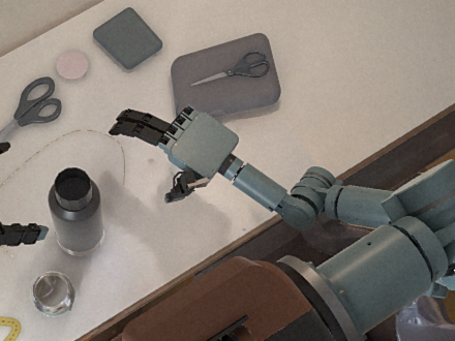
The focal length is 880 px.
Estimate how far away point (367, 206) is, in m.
1.467
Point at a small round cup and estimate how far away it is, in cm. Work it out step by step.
Pixel: (57, 300)
Edge pixels: (45, 272), (59, 315)
Span in pixels = sqrt((59 - 45)^2 + (315 - 272)^2) = 45 px
Actual span ≈ 8.3 cm
Distance = focal length * actual span / span in pixels = 880 * 8.3 / 45 = 162.3 cm
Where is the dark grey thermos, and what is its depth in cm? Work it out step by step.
Pixel: (73, 231)
Edge pixels: (51, 217), (101, 205)
Span in pixels = sqrt((101 - 51)^2 + (217 - 205)^2) = 51 px
Actual span ≈ 9.1 cm
Distance = focal length * actual span / span in pixels = 880 * 9.1 / 51 = 157.0 cm
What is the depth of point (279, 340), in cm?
99.6
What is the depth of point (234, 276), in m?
0.847
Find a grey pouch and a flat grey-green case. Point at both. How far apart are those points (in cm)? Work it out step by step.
Grey pouch: at (240, 93), depth ≈ 176.5 cm
Flat grey-green case: at (122, 41), depth ≈ 182.8 cm
Offset in the image plane ≈ 26.7 cm
Depth offset = 182.8 - 176.5 = 6.3 cm
Total distance = sqrt(offset in the image plane^2 + depth offset^2) = sqrt(26.7^2 + 6.3^2) = 27.4 cm
